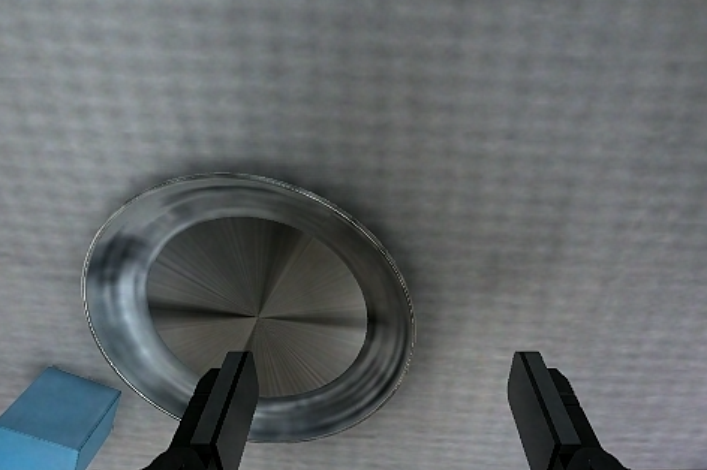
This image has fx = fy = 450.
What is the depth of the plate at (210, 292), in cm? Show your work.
Physical span ~ 13.6 cm
Edge pixels: (85, 255), (411, 357)
Apparent span = sqrt((411 - 85)**2 + (357 - 255)**2) = 342 px
Distance from the camera = focal length * physical span / apparent span = 450 * 13.6 / 342 = 17.9 cm
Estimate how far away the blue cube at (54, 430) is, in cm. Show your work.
Physical span ~ 4.7 cm
Edge pixels: (3, 413), (100, 446)
Apparent span = sqrt((100 - 3)**2 + (446 - 413)**2) = 102 px
Distance from the camera = focal length * physical span / apparent span = 450 * 4.7 / 102 = 20.7 cm
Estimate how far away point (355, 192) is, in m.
0.168
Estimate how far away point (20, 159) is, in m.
0.166
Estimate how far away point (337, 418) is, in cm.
21.8
